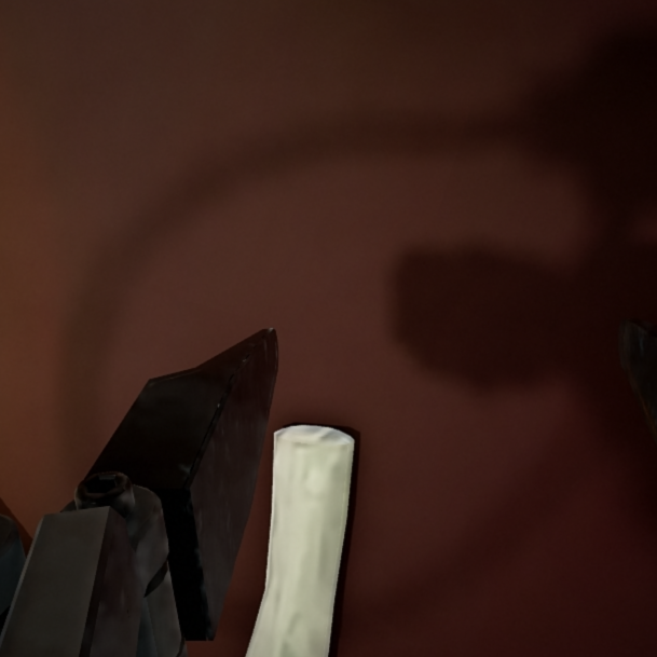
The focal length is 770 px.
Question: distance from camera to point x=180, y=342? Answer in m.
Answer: approx. 0.242 m

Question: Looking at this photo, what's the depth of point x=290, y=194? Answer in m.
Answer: approx. 0.224 m

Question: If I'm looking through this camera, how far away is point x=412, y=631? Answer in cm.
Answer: approx. 27.0 cm

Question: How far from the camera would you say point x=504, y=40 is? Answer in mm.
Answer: approx. 205 mm

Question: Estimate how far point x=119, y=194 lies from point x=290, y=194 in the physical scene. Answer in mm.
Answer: approx. 51 mm

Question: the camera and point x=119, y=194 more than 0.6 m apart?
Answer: no

